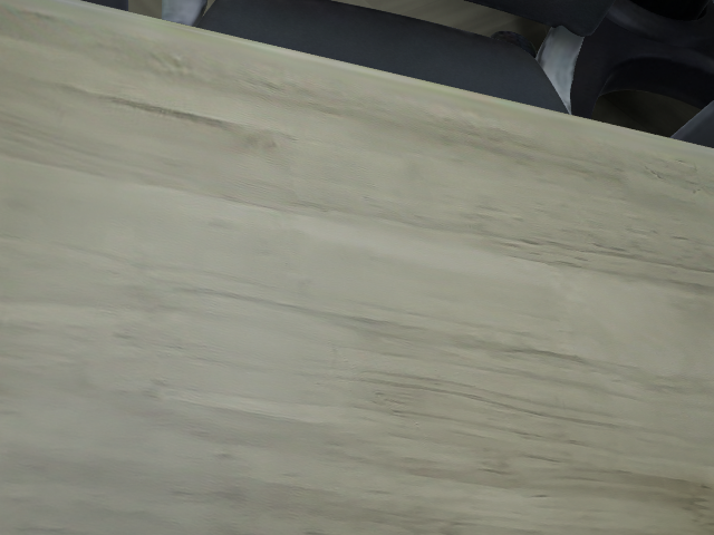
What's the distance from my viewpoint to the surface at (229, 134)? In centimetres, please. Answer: Close to 36.2 centimetres.
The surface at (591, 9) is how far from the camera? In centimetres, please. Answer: 88.3 centimetres or so.
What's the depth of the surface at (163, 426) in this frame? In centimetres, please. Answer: Estimated at 26.3 centimetres.
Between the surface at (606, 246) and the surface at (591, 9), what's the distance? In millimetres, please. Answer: My estimate is 600 millimetres.
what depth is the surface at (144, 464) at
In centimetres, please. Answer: Around 25.3 centimetres.
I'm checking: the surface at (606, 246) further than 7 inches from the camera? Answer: yep
